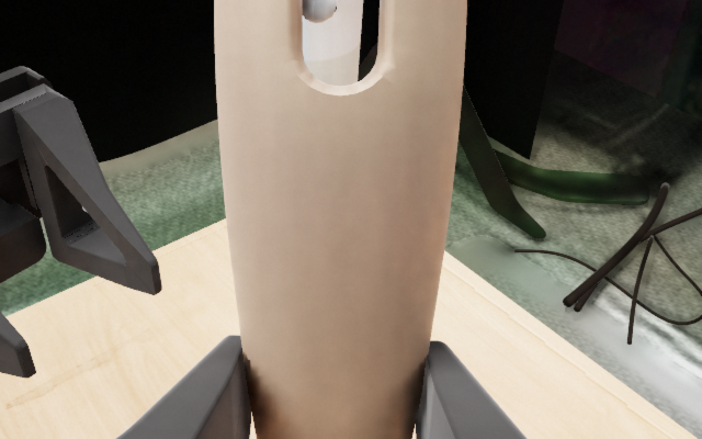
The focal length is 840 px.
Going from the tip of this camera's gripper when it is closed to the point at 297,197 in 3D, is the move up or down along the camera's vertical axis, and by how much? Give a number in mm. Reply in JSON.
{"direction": "up", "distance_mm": 24}

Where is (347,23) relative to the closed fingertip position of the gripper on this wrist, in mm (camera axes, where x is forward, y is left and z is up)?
(25, -2, 54)

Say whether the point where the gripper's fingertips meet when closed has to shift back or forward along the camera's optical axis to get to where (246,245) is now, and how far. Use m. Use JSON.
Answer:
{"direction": "back", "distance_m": 0.024}

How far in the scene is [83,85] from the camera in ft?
4.69

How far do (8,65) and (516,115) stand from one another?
1033 millimetres

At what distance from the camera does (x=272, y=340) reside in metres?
0.10

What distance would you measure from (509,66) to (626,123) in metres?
0.38

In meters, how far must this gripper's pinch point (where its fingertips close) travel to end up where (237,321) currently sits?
0.51

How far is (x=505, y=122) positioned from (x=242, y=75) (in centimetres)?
182.8

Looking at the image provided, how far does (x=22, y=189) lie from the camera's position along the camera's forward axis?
337 mm

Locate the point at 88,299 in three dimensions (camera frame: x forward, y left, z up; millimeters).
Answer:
(631, 198, -60)

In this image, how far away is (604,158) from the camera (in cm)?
186.3

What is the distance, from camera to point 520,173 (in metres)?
1.75

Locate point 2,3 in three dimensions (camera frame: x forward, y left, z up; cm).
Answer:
(126.5, 52.6, 32.5)

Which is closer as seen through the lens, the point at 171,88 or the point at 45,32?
the point at 45,32

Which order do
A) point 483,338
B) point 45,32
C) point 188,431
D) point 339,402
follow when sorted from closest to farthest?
point 188,431
point 339,402
point 483,338
point 45,32

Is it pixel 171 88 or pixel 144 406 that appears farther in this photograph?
pixel 171 88

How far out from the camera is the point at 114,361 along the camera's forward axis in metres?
0.58

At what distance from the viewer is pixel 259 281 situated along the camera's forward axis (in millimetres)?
95

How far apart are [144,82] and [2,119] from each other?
4.068ft

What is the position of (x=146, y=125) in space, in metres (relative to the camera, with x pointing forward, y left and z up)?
(1.540, 0.376, 0.172)

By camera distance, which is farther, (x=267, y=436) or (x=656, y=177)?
(x=656, y=177)

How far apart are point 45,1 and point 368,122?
1.37 meters

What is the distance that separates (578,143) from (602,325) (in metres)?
0.58

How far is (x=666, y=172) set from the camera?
71.88 inches

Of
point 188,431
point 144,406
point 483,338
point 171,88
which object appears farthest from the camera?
point 171,88

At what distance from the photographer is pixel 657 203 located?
167.6cm
